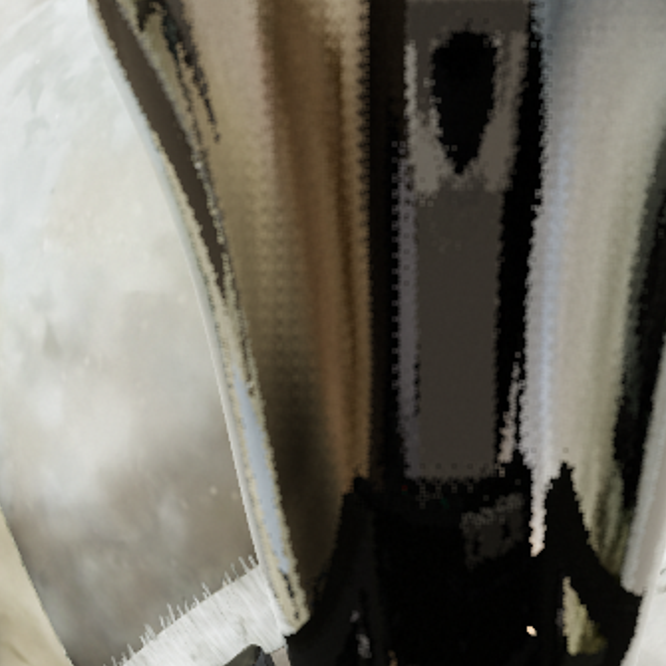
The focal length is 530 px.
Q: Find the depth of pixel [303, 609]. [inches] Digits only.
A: 2.5
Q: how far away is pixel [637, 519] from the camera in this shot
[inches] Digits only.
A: 2.1
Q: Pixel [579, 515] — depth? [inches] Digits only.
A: 1.9
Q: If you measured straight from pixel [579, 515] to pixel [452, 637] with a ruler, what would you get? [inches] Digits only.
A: 0.8
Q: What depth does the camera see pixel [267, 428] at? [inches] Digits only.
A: 2.4
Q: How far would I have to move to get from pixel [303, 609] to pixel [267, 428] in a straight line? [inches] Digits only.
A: 1.0
